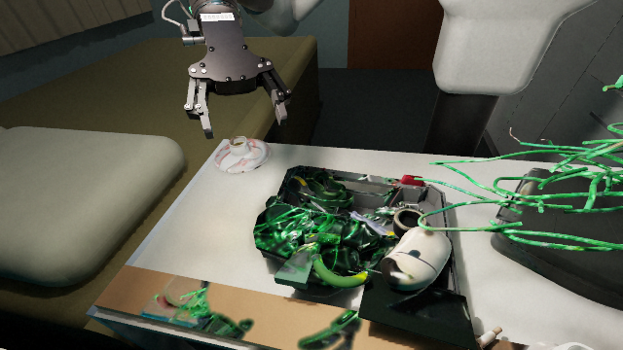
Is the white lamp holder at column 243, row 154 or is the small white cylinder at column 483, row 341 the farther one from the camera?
The white lamp holder.
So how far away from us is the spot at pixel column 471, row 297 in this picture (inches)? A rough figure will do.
Roughly 14 in.
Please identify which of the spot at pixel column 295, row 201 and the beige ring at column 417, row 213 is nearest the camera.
The beige ring at column 417, row 213.
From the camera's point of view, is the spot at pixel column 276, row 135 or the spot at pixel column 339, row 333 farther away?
The spot at pixel column 276, row 135.
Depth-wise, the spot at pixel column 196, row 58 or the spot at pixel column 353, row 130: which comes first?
The spot at pixel column 196, row 58.
